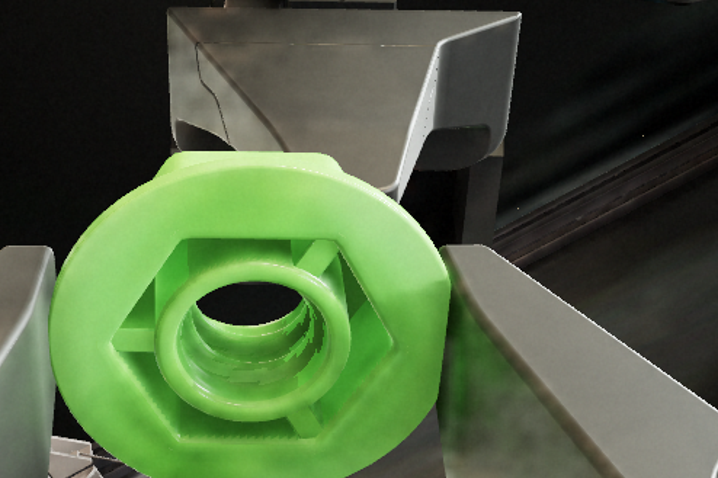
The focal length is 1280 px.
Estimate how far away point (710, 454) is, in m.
0.075
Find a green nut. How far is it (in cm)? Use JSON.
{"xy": [224, 426], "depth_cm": 11.3}
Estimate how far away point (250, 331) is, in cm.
11.8
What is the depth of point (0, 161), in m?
0.703
